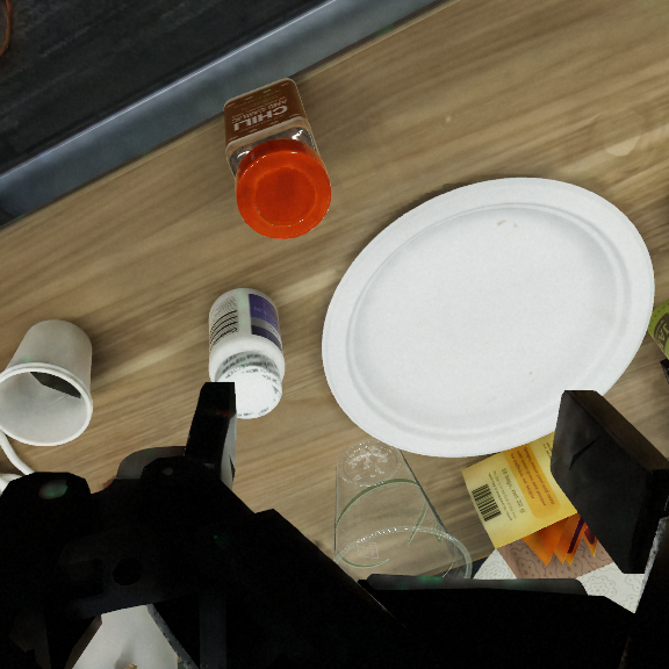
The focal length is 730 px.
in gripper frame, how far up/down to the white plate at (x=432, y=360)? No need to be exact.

12 cm down

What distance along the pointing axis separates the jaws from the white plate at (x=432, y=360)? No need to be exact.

32 cm

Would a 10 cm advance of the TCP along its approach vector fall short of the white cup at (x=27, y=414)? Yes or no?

Yes

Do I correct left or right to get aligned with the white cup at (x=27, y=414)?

Left

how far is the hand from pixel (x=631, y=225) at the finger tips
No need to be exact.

35 cm

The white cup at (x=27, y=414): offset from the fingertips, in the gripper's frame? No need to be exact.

18 cm to the left; 14 cm down; 27 cm forward

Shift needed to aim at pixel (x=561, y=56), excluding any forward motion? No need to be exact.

13 cm to the right; 8 cm up

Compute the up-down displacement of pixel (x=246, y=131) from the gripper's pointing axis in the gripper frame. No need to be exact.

4 cm up

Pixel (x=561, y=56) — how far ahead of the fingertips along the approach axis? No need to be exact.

28 cm

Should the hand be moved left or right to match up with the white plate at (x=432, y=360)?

Right

